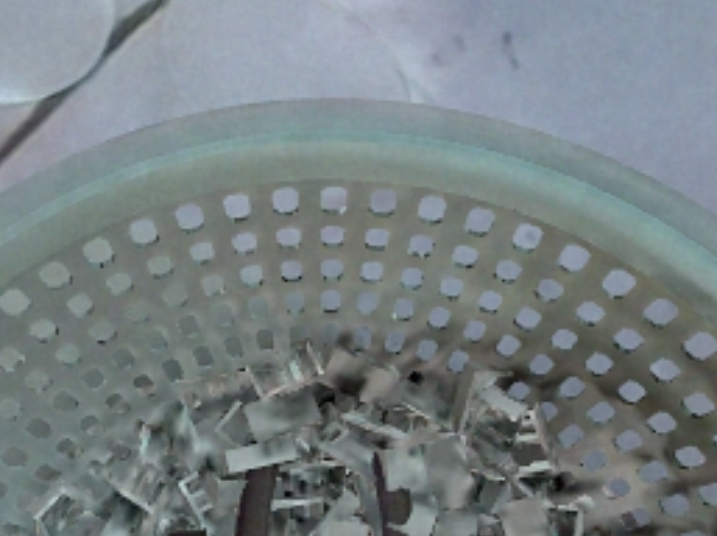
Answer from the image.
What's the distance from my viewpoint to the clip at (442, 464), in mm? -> 198 mm
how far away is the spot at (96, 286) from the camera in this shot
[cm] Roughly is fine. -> 17 cm
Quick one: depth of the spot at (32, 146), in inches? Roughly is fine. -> 10 in
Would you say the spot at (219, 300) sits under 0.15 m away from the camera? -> No
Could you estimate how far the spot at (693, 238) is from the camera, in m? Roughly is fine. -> 0.16 m
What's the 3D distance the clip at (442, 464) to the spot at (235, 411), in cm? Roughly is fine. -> 6 cm
